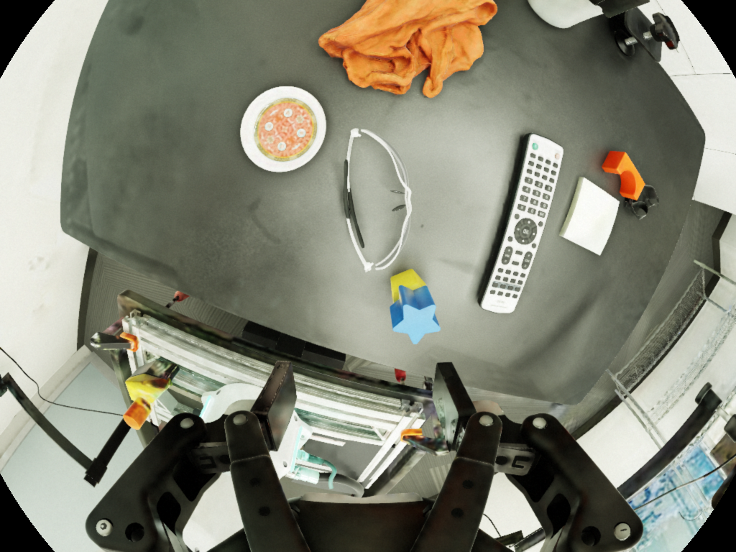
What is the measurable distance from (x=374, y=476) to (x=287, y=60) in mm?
676

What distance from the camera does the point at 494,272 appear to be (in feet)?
0.95

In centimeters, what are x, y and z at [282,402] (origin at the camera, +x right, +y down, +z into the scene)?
(-3.4, 5.0, 10.4)

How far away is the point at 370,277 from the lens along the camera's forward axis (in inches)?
12.44

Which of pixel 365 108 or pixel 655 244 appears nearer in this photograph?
pixel 365 108

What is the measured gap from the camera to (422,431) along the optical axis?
5.430 feet

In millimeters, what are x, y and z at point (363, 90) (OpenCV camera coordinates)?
(-5, -181, 241)

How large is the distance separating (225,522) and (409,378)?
1347 millimetres

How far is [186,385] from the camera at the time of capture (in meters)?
0.38

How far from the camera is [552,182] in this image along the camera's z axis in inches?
9.86

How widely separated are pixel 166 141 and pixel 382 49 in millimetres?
256

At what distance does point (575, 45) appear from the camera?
0.660 feet

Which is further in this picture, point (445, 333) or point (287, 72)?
point (445, 333)

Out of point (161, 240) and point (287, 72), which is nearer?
point (287, 72)

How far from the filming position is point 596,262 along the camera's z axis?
308mm

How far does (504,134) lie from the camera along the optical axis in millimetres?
254

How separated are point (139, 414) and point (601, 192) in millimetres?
705
